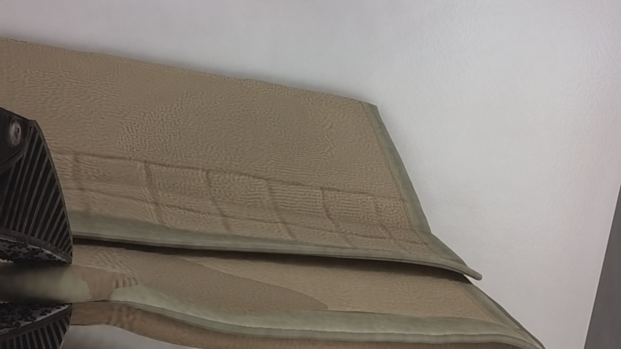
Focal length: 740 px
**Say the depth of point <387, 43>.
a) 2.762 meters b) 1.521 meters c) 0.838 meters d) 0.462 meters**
d) 0.462 meters

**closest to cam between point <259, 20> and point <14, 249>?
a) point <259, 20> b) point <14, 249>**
b) point <14, 249>

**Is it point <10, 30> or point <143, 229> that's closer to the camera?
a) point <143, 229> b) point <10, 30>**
a) point <143, 229>

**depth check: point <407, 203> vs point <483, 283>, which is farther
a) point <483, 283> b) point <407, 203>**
a) point <483, 283>

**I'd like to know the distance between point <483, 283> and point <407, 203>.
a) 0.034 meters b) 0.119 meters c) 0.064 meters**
b) 0.119 meters

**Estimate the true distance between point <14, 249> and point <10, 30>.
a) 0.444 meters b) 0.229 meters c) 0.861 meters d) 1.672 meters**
b) 0.229 meters

